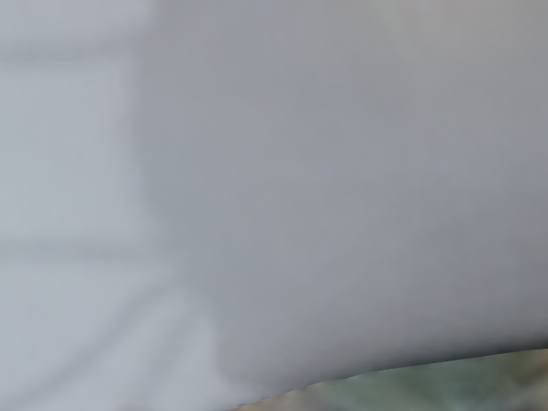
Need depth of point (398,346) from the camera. roughly 24.2 centimeters
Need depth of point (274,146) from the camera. roughly 23.5 centimeters
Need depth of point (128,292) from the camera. roughly 25.8 centimeters
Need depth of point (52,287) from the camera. roughly 26.4 centimeters
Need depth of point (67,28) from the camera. roughly 24.1 centimeters
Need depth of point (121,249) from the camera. roughly 25.5 centimeters
